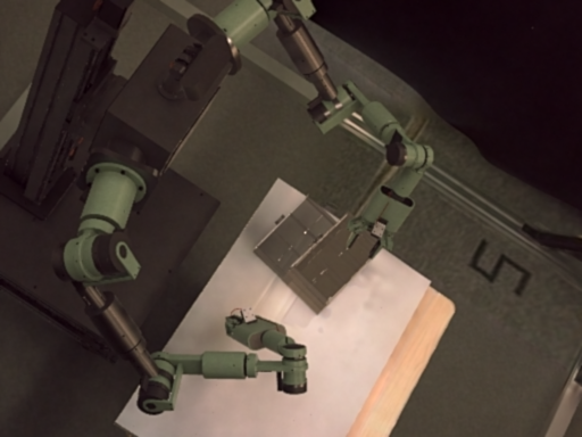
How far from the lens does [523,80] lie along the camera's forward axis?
407.5 centimetres

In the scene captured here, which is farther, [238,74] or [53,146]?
[238,74]

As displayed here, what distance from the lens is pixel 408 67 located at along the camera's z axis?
14.295 ft

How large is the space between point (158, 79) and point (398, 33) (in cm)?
154.6

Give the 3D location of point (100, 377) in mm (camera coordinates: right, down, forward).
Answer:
(-551, 459, 3831)

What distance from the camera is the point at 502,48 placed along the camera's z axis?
398.5cm

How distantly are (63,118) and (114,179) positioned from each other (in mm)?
350

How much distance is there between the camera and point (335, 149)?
436.0cm

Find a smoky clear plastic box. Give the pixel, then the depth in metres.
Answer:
(302, 241), 3.460 metres

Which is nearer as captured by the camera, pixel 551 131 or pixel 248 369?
pixel 248 369

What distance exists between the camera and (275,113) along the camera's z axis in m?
4.339

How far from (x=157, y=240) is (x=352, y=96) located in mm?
701

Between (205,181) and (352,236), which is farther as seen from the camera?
(205,181)

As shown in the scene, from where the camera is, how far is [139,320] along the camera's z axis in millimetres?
3537

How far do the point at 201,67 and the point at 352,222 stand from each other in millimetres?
792

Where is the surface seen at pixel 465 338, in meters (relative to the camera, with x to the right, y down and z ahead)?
(0.561, 0.385, 4.253)

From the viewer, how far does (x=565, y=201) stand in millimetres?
4441

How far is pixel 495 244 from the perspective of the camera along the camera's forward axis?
14.498 feet
